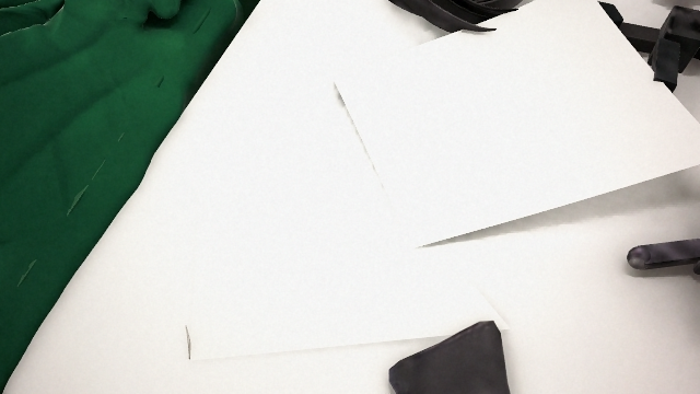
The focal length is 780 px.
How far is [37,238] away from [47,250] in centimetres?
1.2

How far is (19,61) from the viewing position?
2.215ft

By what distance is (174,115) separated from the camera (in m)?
0.724

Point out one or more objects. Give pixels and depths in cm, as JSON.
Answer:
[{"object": "white paper sheet", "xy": [434, 114], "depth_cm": 72.7}]

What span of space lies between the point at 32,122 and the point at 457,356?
402 mm

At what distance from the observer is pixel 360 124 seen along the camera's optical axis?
728 millimetres

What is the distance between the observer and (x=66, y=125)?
0.673 m

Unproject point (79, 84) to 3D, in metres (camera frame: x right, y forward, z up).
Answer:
(-0.238, 0.690, 0.099)

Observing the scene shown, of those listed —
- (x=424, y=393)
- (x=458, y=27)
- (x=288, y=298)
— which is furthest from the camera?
(x=458, y=27)

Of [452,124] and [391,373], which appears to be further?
[452,124]

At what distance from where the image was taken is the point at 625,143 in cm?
69.0

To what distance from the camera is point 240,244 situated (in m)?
0.664

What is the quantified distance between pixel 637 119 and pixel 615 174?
2.50 inches

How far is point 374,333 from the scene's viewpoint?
62.4cm

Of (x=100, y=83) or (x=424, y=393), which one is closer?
(x=424, y=393)

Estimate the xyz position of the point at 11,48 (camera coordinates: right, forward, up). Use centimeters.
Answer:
(-29.3, 67.7, 12.8)

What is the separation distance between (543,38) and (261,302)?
0.370 meters

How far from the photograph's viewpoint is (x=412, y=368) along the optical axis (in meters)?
0.598
